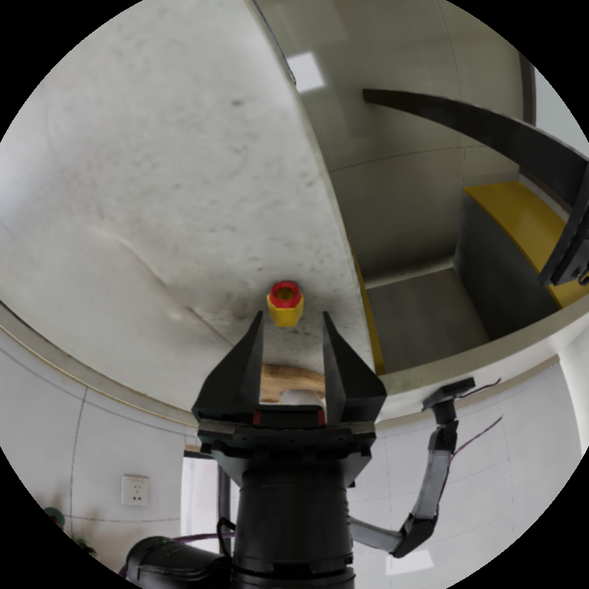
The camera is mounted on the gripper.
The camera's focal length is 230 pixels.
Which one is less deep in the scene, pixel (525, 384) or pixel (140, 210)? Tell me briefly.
Pixel (140, 210) sits closer.
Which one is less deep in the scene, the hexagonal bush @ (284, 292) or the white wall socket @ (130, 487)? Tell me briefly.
The hexagonal bush sits closer.
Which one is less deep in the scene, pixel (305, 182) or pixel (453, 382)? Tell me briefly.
Pixel (305, 182) sits closer.
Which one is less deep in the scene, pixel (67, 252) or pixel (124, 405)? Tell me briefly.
Pixel (67, 252) sits closer.
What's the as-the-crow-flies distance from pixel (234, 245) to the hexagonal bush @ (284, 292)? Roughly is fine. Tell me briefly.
About 5 centimetres.
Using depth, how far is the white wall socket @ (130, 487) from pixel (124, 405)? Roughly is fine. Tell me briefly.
Around 23 centimetres, point to point.
